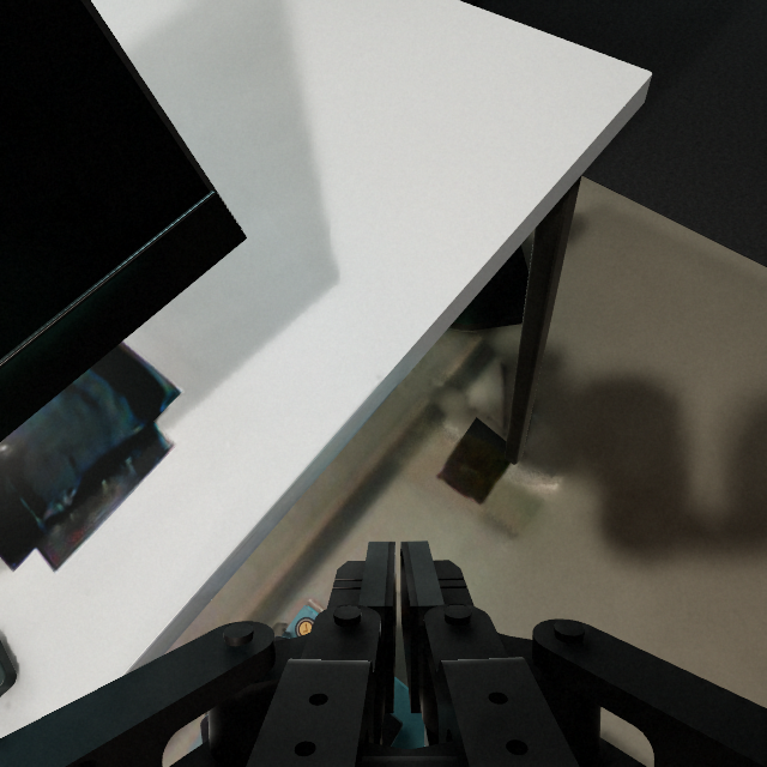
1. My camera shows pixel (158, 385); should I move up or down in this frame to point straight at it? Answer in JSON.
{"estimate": "up"}
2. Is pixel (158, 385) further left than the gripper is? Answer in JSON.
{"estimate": true}
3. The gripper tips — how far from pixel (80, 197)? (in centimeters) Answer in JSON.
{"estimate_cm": 17.2}
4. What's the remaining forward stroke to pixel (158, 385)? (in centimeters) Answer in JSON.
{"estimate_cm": 27.1}
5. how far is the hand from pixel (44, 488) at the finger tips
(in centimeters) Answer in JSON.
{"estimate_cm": 33.5}
